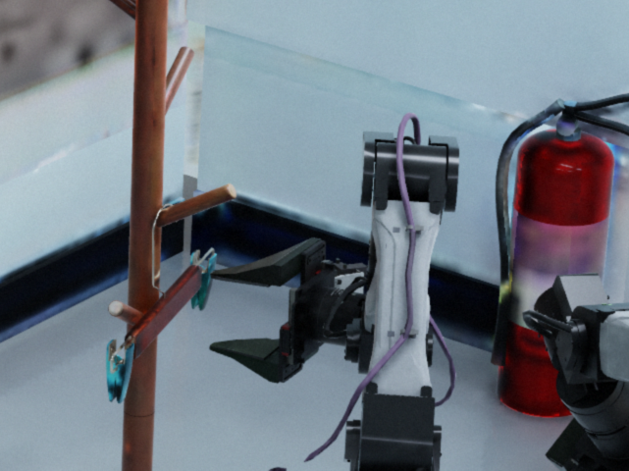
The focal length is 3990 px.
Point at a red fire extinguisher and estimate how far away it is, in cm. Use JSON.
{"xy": [580, 192], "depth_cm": 562.0}
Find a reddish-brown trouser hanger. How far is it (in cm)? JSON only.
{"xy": [119, 374], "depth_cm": 394.6}
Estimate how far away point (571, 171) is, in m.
5.609
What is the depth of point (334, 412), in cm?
573.2
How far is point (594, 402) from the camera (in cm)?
335.7
